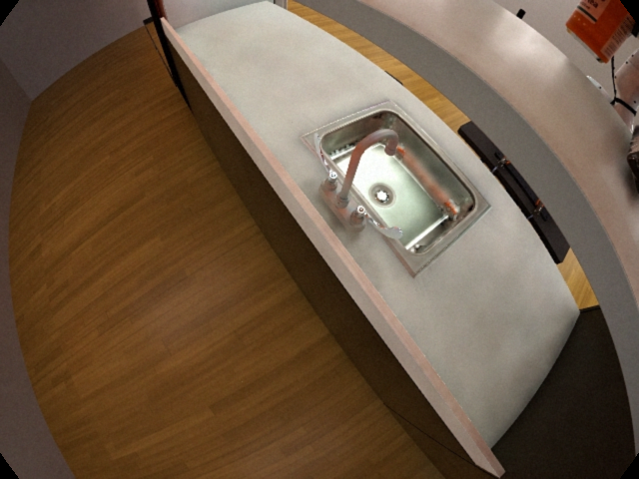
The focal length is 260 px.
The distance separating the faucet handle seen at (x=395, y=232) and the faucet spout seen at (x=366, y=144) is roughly 186 mm.
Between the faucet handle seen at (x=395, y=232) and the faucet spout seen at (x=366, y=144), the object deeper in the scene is the faucet handle.
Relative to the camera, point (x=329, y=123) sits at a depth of 719 mm.
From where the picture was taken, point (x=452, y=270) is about 591 mm away.
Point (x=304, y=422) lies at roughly 1152 mm from the camera.
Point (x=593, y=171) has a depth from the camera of 82 mm.
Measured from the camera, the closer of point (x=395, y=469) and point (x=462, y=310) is point (x=462, y=310).
